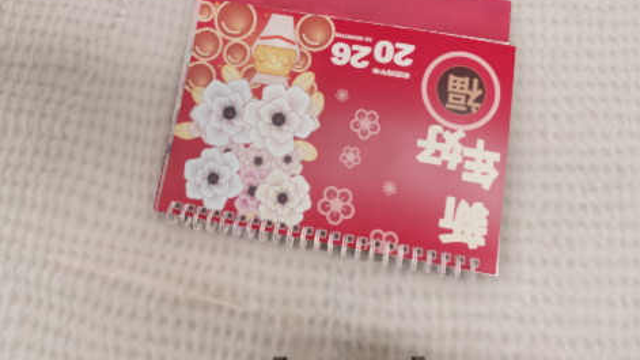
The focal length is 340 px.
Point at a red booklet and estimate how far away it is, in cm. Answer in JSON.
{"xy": [398, 90], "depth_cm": 20.7}
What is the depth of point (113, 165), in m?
0.219
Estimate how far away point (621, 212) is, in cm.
21.2
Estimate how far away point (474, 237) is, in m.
0.196
